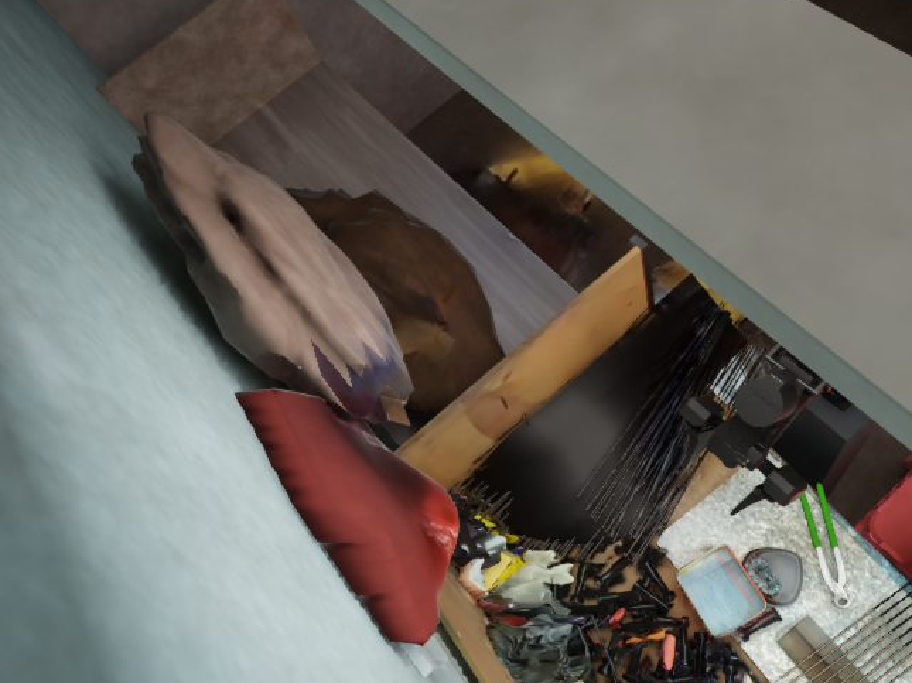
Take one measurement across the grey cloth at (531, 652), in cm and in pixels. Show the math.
Actual size ≈ 13.8 cm
Edge pixels: (502, 665), (581, 631)
Size in the image = sqrt((581 - 502)^2 + (665 - 631)^2) = 86 px
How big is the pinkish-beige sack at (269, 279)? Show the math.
Actual size ≈ 53.2 cm
Edge pixels: (138, 135), (401, 424)
Size in the image = sqrt((401 - 138)^2 + (424 - 135)^2) = 391 px
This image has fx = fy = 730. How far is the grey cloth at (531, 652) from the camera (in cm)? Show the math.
Depth = focal length * actual size / size in the image = 730 * 13.8 / 86 = 117.1 cm
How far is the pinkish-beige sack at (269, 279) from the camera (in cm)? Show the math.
Depth = focal length * actual size / size in the image = 730 * 53.2 / 391 = 99.3 cm
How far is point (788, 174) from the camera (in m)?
0.371
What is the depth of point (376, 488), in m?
0.898
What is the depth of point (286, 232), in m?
1.001
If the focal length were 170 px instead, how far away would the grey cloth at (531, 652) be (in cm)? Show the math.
Depth = focal length * actual size / size in the image = 170 * 13.8 / 86 = 27.3 cm
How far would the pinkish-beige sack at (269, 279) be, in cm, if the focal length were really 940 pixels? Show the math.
Depth = focal length * actual size / size in the image = 940 * 53.2 / 391 = 127.9 cm
